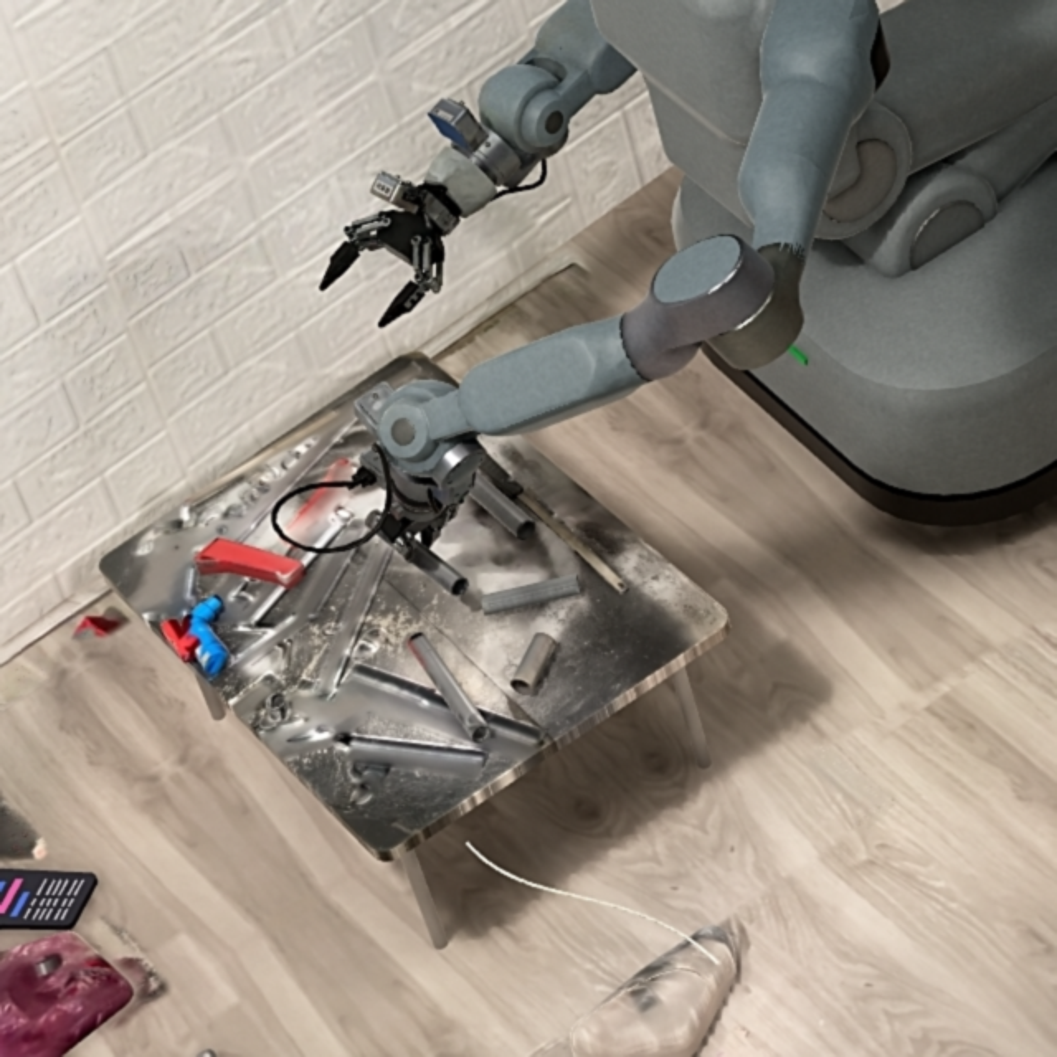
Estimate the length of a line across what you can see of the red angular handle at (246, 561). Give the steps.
Real span ≈ 12.6 cm
Edge pixels: (196, 553), (307, 572)
Apparent span = √((307 - 196)² + (572 - 553)²) = 113 px
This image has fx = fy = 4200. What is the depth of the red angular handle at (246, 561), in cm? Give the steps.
Distance = focal length × real span / apparent span = 4200 × 12.6 / 113 = 468.3 cm
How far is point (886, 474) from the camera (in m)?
4.552
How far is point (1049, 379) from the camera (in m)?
4.456
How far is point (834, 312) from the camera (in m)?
4.527
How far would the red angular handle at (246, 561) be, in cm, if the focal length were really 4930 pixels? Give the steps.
Distance = focal length × real span / apparent span = 4930 × 12.6 / 113 = 549.7 cm
